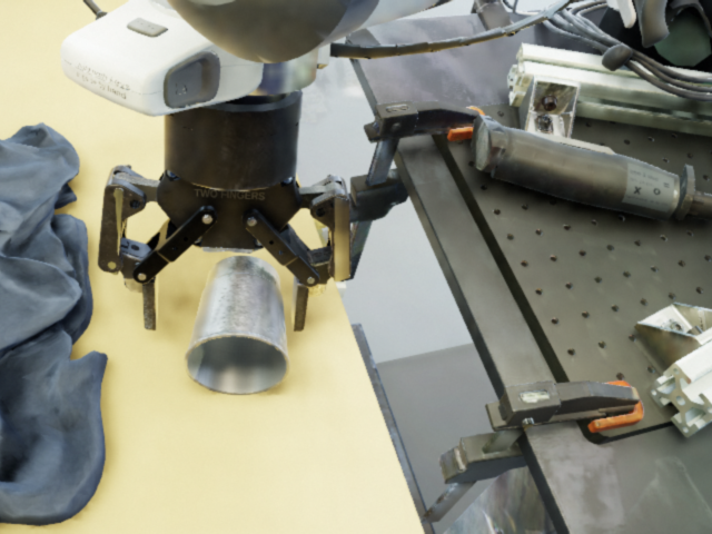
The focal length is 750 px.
<question>At what distance from the camera does pixel [51, 450] appear? Round it.</question>
<answer>Around 42cm.</answer>
<question>For this photo, is the dark grey cylinder seen at [501, 156] or pixel [709, 36] closer to the camera?</question>
<answer>The dark grey cylinder seen at [501, 156].</answer>
<question>pixel [197, 104] or pixel [649, 492] nearer to camera</question>
<answer>Pixel [197, 104].</answer>
<question>Which is nearest the camera out of pixel [206, 346] and pixel [649, 258]?</question>
<answer>Pixel [206, 346].</answer>
<question>Let me know the depth of the metal cup seen at [220, 334]. Round it.</question>
<answer>Around 43cm.</answer>
<question>Checking: how far is pixel [28, 307] from my camera right now? Round it.</question>
<answer>Around 46cm.</answer>
